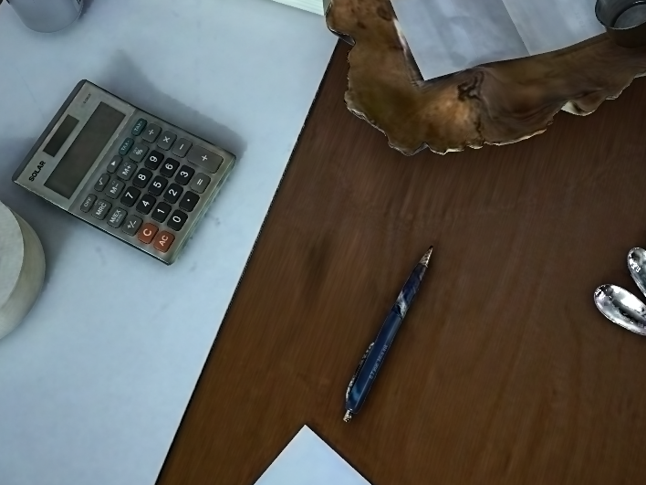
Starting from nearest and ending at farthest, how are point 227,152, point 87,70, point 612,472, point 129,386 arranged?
point 612,472 < point 129,386 < point 227,152 < point 87,70

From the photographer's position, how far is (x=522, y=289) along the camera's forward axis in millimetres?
586

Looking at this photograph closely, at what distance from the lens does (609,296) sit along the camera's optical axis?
575 mm

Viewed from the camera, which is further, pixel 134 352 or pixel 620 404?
pixel 134 352

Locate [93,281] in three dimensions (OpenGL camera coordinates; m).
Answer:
(-0.173, -0.030, -0.611)

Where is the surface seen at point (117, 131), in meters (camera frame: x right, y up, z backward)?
(-0.162, 0.088, -0.636)

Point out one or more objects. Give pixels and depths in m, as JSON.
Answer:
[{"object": "grey calculator", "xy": [141, 178], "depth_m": 0.620}, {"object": "white paper", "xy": [545, 25], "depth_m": 0.644}]

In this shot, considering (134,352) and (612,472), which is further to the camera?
(134,352)

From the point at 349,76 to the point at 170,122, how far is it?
0.156 meters

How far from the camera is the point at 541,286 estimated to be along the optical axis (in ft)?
1.922

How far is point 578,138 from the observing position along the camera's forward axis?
623 mm

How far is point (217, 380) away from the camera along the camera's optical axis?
0.582 meters

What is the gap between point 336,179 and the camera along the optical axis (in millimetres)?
627

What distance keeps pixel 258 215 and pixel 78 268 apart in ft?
0.467

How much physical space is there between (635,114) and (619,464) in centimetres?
26.9

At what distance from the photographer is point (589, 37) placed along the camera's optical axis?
0.637 metres

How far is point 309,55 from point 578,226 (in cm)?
25.8

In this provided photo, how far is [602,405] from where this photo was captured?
1.819 ft
